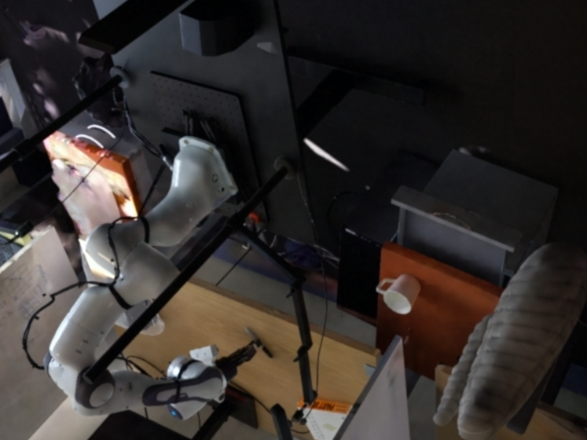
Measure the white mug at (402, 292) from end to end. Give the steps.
Physical size ~ 12.4 cm
Opposite edges: (380, 282), (415, 299)
Apparent size = sqrt((415 - 380)**2 + (299 - 282)**2) = 39 px
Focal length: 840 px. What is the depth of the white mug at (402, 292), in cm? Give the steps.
Depth = focal length * physical size / apparent size = 840 * 12.4 / 39 = 267.1 cm
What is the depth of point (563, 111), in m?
2.663
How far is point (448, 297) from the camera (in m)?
2.558
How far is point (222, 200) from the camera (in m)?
2.314
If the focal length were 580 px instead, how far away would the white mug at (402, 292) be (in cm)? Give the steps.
Depth = focal length * physical size / apparent size = 580 * 12.4 / 39 = 184.4 cm
